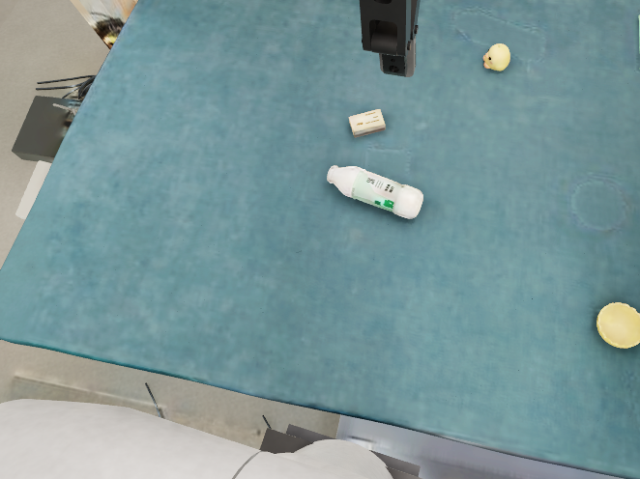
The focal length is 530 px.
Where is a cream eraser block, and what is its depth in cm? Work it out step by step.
Pixel: (367, 126)
Endpoints: (351, 127), (383, 119)
Size in the image = √((383 − 351)² + (127 − 119)²) = 33 px
Physical size ≈ 4.4 cm
Depth = focal length × physical size ÷ size in the image = 530 × 4.4 ÷ 33 = 70.7 cm
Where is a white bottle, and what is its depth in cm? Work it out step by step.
Pixel: (389, 199)
Endpoints: (328, 172), (420, 206)
Size in the image = √((420 − 328)² + (206 − 172)²) = 98 px
Physical size ≈ 11.9 cm
Depth = focal length × physical size ÷ size in the image = 530 × 11.9 ÷ 98 = 64.4 cm
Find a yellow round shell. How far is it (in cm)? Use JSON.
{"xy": [626, 321], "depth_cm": 56.7}
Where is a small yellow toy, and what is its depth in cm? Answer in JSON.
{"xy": [495, 61], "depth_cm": 71.8}
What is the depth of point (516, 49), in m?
0.749
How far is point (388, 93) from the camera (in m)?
0.729
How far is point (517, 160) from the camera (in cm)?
66.8
